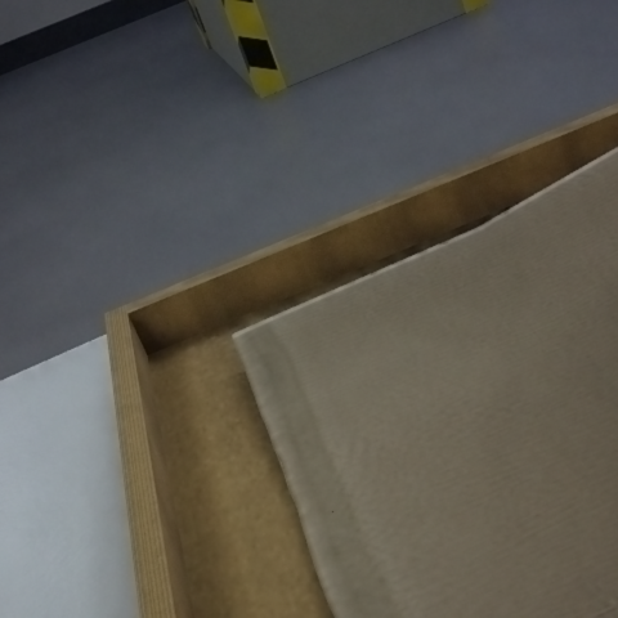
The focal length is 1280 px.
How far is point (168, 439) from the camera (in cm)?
38.0
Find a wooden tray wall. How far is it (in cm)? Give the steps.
Position in the image: (607, 128)
Opposite edges: (416, 185), (437, 235)
Size in pixels = sqrt((437 - 416)**2 + (235 - 185)**2) = 54 px
Physical size ~ 1.9 cm
Distance = focal length * physical size / size in pixels = 1280 * 1.9 / 54 = 45.0 cm
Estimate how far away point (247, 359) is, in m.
0.382
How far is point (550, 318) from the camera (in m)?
0.350
